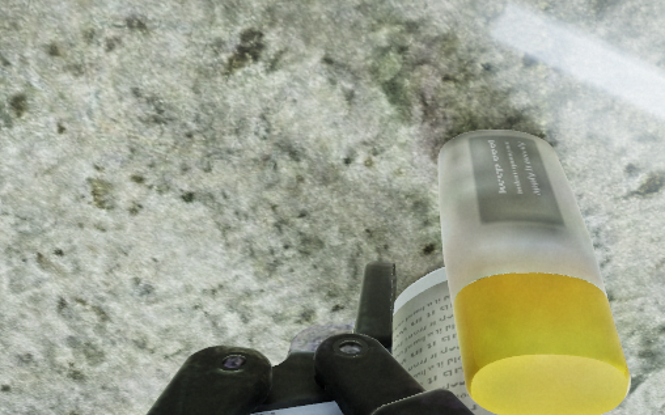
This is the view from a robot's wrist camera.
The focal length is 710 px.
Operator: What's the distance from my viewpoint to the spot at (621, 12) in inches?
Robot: 8.5 inches
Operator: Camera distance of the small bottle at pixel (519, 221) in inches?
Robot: 7.3 inches
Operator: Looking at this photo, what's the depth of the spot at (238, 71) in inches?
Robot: 9.5 inches
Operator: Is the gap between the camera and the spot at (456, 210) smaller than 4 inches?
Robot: No
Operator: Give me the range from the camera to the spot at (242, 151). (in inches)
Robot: 10.1 inches
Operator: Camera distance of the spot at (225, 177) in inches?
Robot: 10.4 inches
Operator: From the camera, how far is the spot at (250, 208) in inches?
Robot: 10.6 inches
